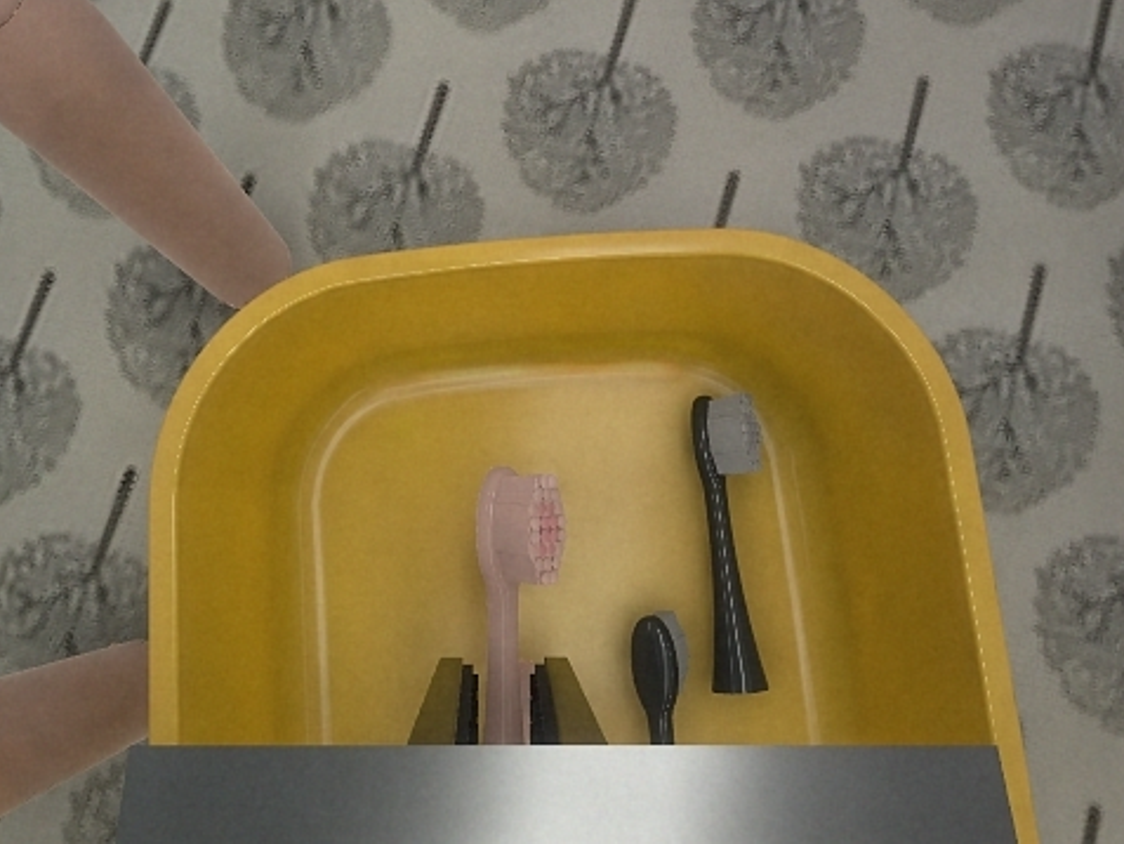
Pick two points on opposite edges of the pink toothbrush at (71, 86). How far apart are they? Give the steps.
Real size ~ 2.3 cm
Endpoints: (20, 138), (122, 36)
Apparent size = sqrt((122 - 20)**2 + (138 - 36)**2) = 144 px
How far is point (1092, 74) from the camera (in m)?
0.261
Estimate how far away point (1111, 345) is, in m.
0.248
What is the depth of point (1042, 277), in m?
0.251
